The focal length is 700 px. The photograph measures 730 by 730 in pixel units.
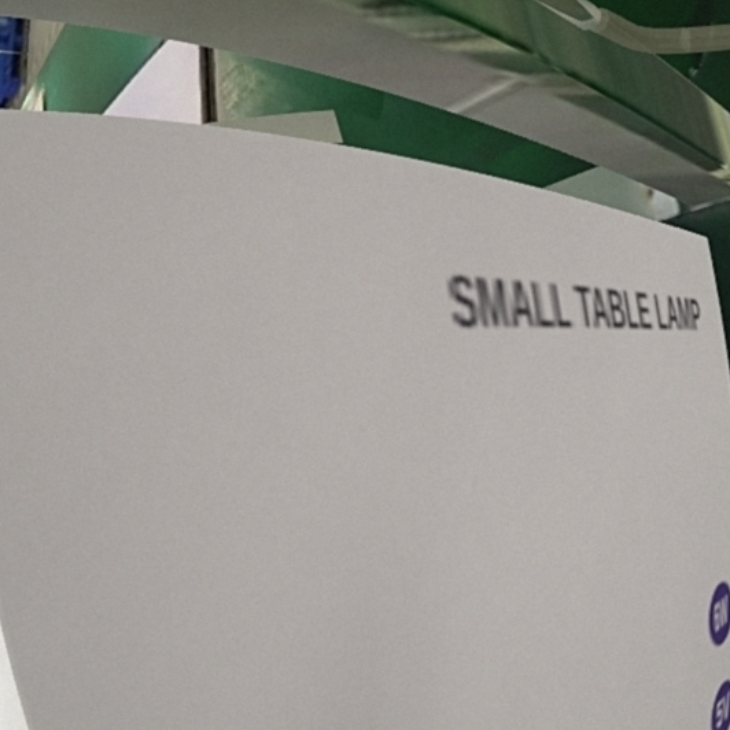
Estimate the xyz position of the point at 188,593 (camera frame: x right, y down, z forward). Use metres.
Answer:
(-0.023, 0.029, 0.085)

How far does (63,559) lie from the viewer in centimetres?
7.6

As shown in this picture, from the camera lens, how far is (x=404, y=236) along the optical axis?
0.393 feet

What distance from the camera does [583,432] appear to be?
0.146 meters

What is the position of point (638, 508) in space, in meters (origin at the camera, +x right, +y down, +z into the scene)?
(0.066, 0.034, 0.157)

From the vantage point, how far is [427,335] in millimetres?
120

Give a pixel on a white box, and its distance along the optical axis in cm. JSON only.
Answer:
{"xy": [205, 593], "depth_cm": 8.7}

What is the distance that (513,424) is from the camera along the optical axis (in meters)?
0.131

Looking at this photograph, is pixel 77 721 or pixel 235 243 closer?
pixel 77 721

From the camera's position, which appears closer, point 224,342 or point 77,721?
point 77,721

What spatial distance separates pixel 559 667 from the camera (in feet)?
0.425

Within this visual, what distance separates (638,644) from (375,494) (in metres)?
0.091

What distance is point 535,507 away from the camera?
0.132m

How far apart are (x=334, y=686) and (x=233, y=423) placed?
42 millimetres

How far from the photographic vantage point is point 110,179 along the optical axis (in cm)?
8.8

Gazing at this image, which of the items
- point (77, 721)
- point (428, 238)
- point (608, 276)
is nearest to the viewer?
point (77, 721)

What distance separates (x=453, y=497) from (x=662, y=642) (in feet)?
0.288

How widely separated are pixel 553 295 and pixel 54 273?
0.336 feet
